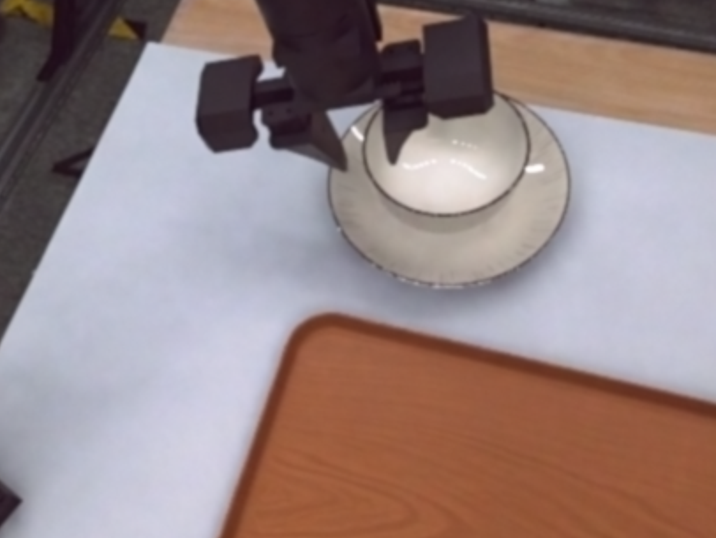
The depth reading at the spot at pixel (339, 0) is 41.7 centimeters.
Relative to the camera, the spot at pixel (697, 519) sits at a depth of 49.2 centimeters.
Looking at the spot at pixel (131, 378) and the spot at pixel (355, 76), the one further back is the spot at pixel (131, 378).
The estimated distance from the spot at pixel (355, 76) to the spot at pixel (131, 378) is 27.5 centimeters.
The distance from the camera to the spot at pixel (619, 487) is 50.4 centimeters.
